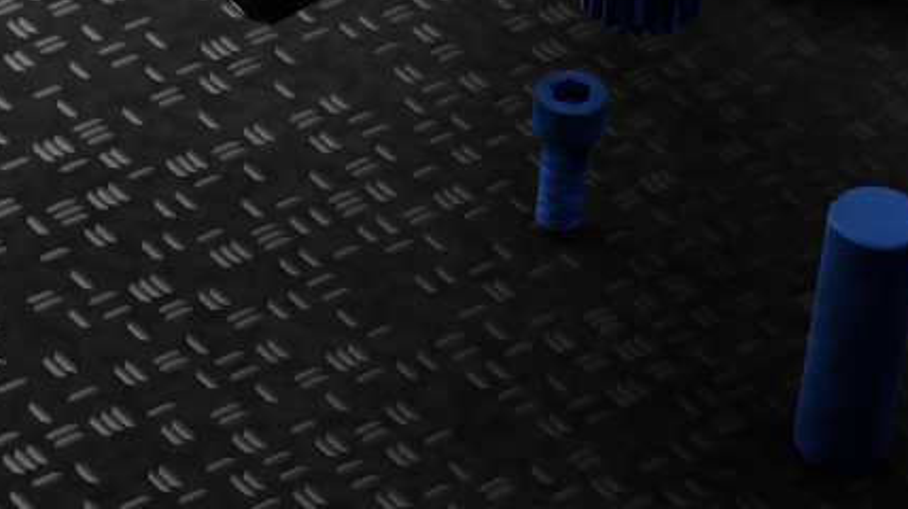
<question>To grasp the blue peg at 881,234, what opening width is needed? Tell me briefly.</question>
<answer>The blue peg at 881,234 measures 1.6 centimetres across.</answer>
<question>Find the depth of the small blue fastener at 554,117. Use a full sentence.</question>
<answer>The depth at the small blue fastener at 554,117 is 75.5 centimetres.</answer>
